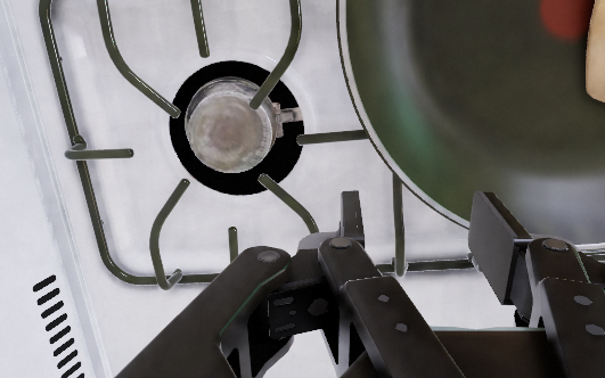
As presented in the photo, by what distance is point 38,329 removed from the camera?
1.136ft

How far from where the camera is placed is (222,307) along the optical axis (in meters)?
0.10

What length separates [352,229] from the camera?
0.14 metres

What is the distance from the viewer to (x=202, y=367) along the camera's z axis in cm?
8.3

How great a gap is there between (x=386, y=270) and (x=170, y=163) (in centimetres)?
18.6

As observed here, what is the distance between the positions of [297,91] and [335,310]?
246 mm

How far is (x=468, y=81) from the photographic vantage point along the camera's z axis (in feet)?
0.93

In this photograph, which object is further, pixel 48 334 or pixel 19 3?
pixel 48 334

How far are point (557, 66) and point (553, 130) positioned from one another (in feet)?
0.12

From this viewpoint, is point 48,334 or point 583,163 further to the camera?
point 48,334

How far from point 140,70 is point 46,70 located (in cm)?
6.2

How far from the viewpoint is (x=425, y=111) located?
284 mm

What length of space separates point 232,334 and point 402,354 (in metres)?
0.04

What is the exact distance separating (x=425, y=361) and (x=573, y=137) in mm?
265

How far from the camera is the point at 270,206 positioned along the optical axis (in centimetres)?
38.0

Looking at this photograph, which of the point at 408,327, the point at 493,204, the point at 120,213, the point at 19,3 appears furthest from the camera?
the point at 120,213

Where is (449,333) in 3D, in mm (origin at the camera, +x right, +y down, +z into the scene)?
(30, 29, 95)

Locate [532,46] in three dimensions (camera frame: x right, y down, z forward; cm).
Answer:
(13.4, -8.3, 27.5)

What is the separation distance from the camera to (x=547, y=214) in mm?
280

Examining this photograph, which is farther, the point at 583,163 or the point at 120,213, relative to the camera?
the point at 120,213

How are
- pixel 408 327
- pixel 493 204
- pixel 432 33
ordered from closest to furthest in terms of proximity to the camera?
pixel 408 327, pixel 493 204, pixel 432 33

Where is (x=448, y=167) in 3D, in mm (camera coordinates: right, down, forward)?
(87, -13, 282)

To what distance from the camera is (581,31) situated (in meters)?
0.27
